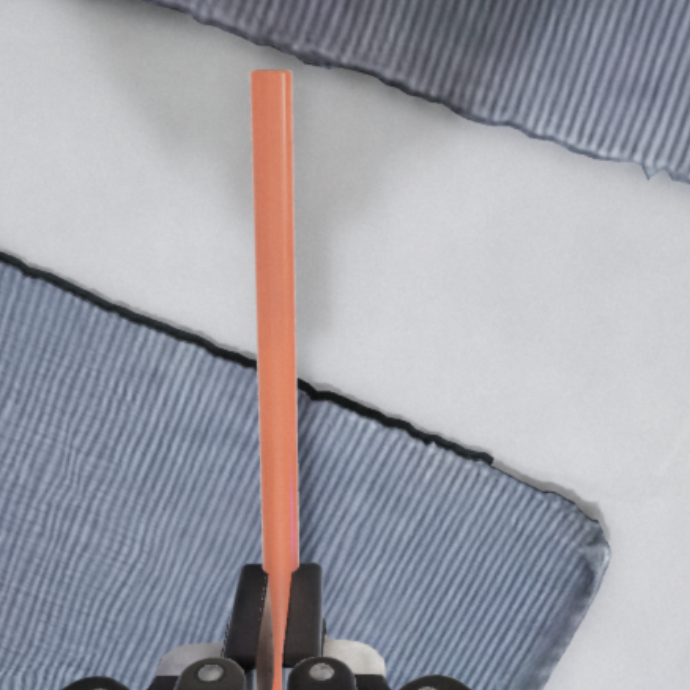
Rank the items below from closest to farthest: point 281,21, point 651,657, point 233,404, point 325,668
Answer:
point 325,668, point 281,21, point 233,404, point 651,657

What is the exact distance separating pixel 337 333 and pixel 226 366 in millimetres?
33

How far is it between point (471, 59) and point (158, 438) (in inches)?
5.27

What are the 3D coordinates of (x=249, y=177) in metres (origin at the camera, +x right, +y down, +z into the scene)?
(-0.026, -0.045, 0.214)

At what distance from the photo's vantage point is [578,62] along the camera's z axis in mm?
206

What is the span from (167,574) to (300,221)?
11.3 centimetres

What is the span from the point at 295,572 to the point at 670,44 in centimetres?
16.0

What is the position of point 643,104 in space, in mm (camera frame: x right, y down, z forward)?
(77, -62, 208)

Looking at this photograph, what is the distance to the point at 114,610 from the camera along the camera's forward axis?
0.795ft

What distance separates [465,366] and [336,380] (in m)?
0.037

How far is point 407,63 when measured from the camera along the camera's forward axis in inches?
8.07

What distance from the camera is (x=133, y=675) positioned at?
0.248 meters

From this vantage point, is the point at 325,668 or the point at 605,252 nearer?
the point at 325,668

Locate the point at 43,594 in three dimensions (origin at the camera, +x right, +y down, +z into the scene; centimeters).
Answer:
(-9.2, 7.6, 24.1)

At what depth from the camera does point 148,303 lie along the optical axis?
22.2 cm

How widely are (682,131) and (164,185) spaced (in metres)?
0.137

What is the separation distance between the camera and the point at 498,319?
225mm

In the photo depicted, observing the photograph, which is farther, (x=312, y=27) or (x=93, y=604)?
(x=93, y=604)

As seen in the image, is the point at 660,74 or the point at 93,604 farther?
the point at 93,604

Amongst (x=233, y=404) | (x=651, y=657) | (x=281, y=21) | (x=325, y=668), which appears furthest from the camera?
(x=651, y=657)

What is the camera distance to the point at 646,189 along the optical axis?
0.217m

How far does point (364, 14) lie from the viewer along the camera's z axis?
0.202 m

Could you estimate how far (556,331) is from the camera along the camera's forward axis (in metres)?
0.226
